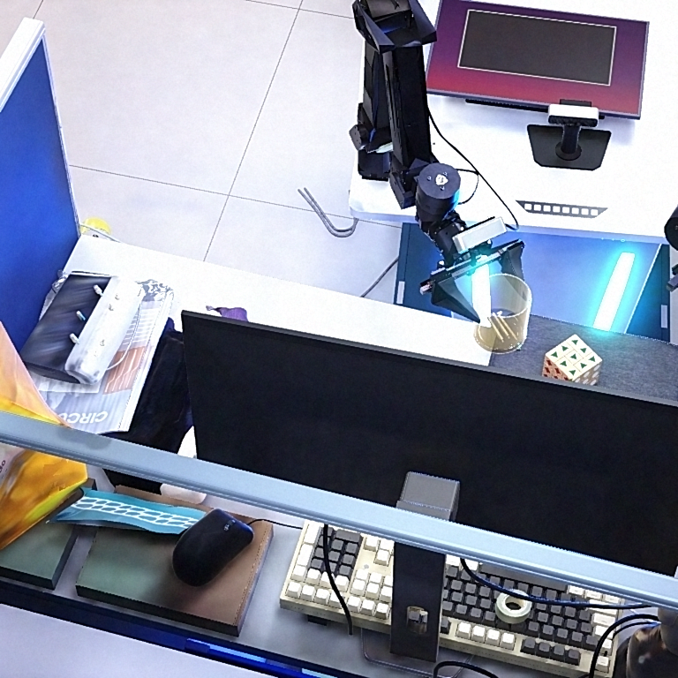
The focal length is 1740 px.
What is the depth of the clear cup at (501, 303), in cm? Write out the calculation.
Physical size ≈ 11.4 cm
Opposite edges: (497, 353), (505, 273)
Apparent size = √((505 - 497)² + (353 - 273)²) = 80 px
Depth = focal length · physical size / apparent size = 1740 · 11.4 / 80 = 247.9 cm
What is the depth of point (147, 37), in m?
4.02
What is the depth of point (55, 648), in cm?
228.4
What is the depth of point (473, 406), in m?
1.94
